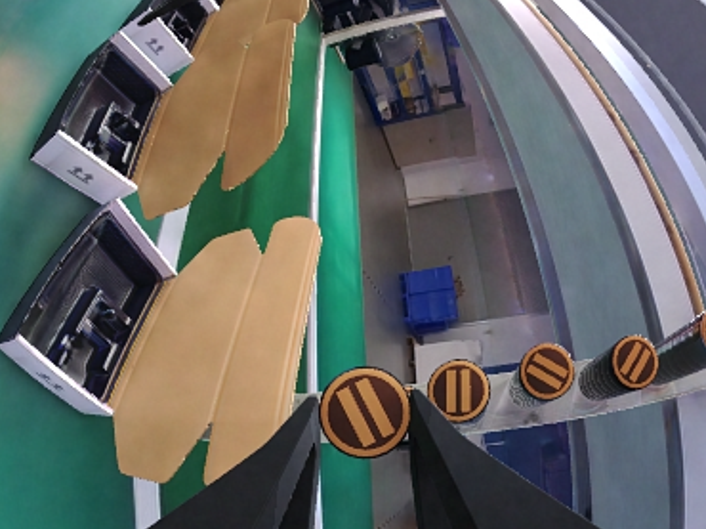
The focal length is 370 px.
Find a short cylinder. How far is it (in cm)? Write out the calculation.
Position in the image: (371, 413)
Edge pixels: (364, 366), (364, 457)
Size in the image = 457 − 366 = 91 px
Real size ≈ 2.8 cm
Depth = focal length × real size / size in the image = 370 × 2.8 / 91 = 11.4 cm
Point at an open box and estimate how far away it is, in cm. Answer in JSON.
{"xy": [233, 79], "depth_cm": 32.4}
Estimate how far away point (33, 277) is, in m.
0.242
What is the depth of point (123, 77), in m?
0.324
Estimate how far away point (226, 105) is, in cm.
31.2
